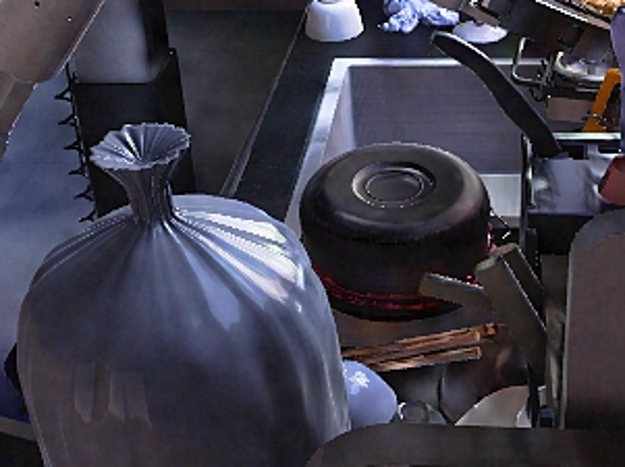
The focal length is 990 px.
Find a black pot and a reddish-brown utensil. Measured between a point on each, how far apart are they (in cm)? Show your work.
Black pot: pixel (378, 200), depth ≈ 104.6 cm
Reddish-brown utensil: pixel (623, 183), depth ≈ 64.1 cm
Offset across the image ≈ 16.6 cm
Depth offset = 104.6 - 64.1 = 40.5 cm
Total distance = sqrt(offset across the image^2 + depth offset^2) = sqrt(16.6^2 + 40.5^2) = 43.8 cm
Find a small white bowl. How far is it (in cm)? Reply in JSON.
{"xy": [329, 7], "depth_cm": 164.8}
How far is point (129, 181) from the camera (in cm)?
60.9
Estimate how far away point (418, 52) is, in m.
1.602
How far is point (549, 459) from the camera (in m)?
0.423
